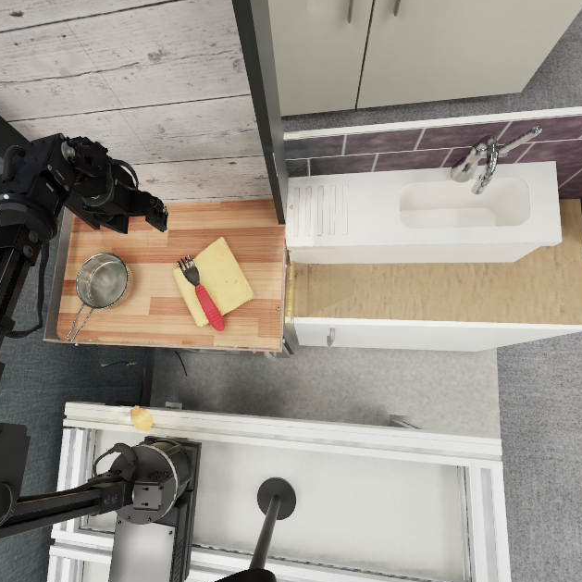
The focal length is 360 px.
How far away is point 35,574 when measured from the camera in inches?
22.84

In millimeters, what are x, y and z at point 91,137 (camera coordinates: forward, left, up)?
(454, 267, 200)

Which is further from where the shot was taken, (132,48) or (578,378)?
(578,378)

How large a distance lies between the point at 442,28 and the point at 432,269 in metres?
0.673

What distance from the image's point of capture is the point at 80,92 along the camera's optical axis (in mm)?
383

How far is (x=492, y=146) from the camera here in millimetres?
517

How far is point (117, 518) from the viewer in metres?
0.431

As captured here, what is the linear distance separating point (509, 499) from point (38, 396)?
1.152 metres

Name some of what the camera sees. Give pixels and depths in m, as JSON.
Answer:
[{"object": "silver pot", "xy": [93, 285], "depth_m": 0.598}, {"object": "white cupboard", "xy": [434, 338], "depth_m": 0.833}, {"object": "yellow cloth", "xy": [220, 262], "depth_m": 0.592}, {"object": "fork", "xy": [217, 318], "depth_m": 0.558}]

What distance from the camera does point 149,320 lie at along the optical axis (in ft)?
1.899

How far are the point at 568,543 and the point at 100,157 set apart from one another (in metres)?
1.303

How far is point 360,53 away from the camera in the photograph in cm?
106.3

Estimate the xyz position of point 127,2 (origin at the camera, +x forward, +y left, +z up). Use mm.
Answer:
(299, 139, 235)

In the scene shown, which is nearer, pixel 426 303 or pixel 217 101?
pixel 217 101

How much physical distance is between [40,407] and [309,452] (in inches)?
20.31

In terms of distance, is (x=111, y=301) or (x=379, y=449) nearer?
(x=379, y=449)

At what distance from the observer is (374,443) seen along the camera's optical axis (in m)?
0.529

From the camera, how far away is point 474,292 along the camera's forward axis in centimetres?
69.4
